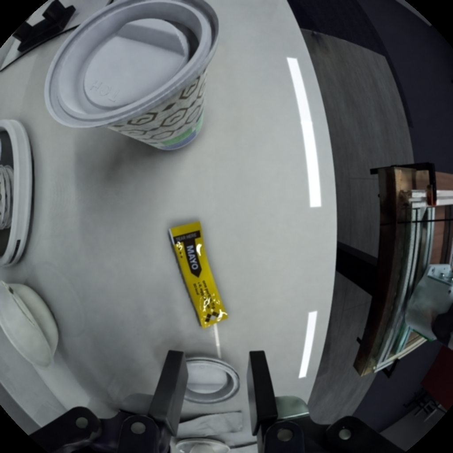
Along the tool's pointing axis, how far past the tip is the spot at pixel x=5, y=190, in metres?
0.066 metres
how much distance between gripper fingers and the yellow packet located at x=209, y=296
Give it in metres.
0.109 metres
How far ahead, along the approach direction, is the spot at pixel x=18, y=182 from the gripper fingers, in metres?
0.077 metres
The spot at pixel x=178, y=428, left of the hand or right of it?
Left
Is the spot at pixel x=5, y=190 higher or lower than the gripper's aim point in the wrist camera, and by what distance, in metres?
Up by 0.102 metres
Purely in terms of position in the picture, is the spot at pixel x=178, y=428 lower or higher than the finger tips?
Lower
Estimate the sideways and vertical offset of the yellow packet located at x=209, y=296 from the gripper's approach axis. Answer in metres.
Left by 0.012 metres, then down by 0.020 metres
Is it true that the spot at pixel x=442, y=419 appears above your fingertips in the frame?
No
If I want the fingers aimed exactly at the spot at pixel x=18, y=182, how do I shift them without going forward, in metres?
Left by 0.241 metres, then up by 0.109 metres
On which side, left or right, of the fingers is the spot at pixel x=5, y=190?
Left
